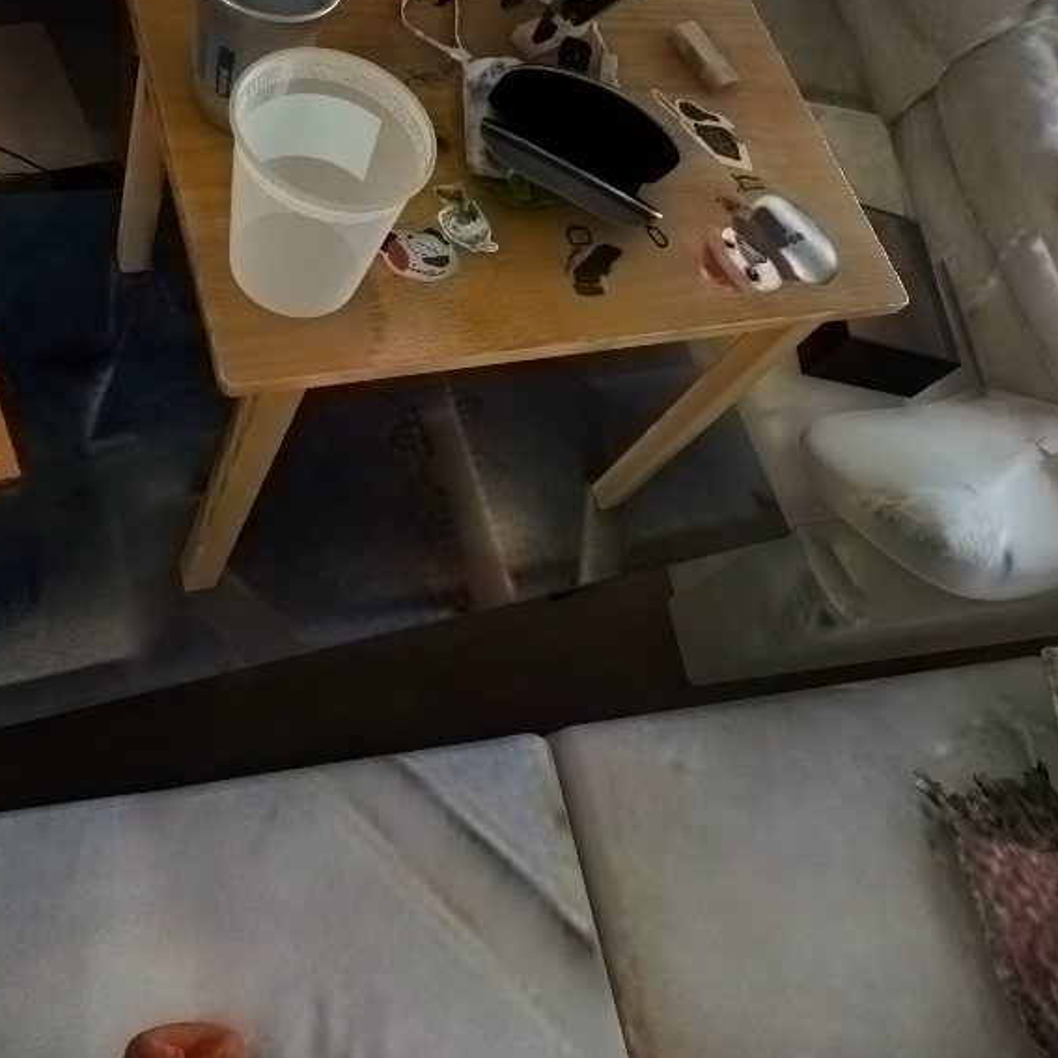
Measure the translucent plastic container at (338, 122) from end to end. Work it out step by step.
True size ≈ 16.1 cm
Endpoints: (333, 50), (333, 311)
Size in the image = 311 − 50 = 261 px
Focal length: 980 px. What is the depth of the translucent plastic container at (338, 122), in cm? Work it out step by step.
Distance = focal length × true size ÷ size in the image = 980 × 16.1 ÷ 261 = 60.5 cm
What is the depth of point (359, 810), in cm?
107.6
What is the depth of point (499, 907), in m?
1.07
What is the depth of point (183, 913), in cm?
96.7
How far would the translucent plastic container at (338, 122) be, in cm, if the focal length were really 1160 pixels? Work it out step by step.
Distance = focal length × true size ÷ size in the image = 1160 × 16.1 ÷ 261 = 71.6 cm
